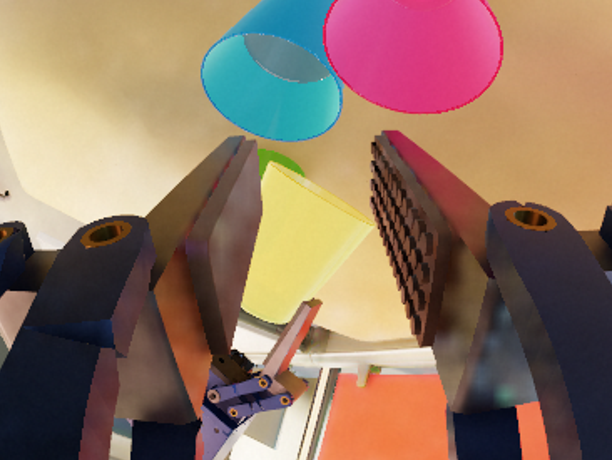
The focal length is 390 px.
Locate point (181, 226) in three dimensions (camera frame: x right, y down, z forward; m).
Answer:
(-0.017, 0.000, 0.051)

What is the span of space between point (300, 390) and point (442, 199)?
8.93 inches

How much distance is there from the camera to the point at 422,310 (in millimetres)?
55

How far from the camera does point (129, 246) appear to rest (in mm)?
36

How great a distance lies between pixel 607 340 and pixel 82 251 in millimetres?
46

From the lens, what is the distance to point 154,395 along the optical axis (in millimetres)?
44

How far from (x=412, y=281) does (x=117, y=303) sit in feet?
0.140

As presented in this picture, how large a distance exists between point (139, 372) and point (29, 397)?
0.95 inches

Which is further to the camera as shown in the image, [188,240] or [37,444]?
[188,240]

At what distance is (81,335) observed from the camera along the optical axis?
2.6 cm

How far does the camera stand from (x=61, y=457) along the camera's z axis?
16 millimetres

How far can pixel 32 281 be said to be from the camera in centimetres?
3.9

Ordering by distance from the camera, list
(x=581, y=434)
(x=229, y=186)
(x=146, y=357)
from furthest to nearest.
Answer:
(x=229, y=186) → (x=146, y=357) → (x=581, y=434)

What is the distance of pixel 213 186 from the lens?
0.211ft

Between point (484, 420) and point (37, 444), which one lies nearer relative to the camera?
point (37, 444)

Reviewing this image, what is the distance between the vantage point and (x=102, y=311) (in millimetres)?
27

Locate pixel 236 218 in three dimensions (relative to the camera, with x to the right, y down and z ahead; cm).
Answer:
(-1.2, -0.2, 6.8)
